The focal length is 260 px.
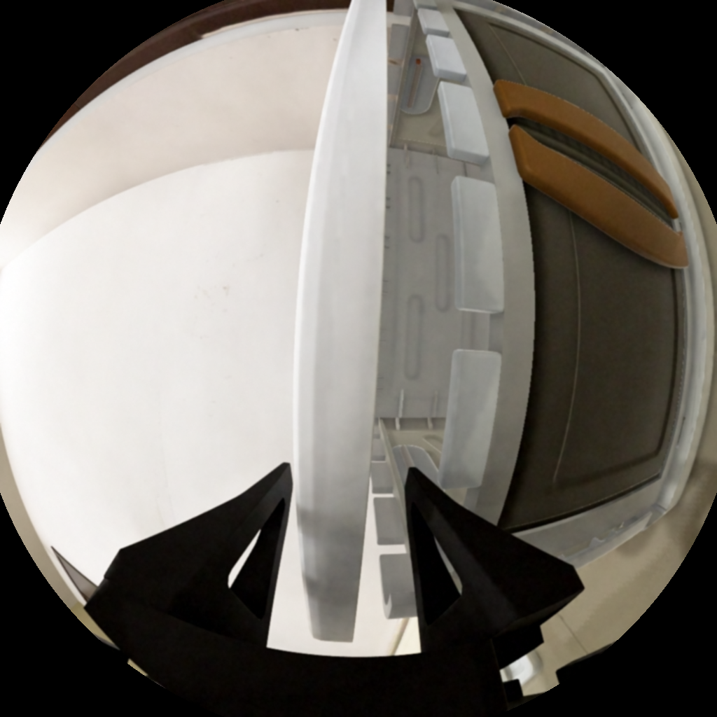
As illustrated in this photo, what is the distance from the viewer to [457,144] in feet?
0.265

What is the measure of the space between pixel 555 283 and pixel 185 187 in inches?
27.95

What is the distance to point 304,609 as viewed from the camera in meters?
0.494

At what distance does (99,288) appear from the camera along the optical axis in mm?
445

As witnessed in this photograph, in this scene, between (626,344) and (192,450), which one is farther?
(192,450)

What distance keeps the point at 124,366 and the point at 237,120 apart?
23.23 inches

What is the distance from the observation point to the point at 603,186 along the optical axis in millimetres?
72

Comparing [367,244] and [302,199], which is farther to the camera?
[302,199]

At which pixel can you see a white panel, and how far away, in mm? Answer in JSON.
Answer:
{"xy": [349, 259], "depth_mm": 59}

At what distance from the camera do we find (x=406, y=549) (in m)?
0.148

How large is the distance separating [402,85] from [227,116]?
1.065ft

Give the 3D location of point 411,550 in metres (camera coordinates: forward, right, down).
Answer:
(0.080, 0.020, 0.073)

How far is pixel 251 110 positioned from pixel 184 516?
894 mm

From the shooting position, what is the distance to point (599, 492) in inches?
3.71

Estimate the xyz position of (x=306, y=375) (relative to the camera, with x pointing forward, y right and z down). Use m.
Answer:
(0.062, -0.012, 0.004)

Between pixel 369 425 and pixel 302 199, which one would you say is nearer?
pixel 369 425

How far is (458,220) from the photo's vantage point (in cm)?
8.5

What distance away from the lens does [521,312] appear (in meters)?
0.087
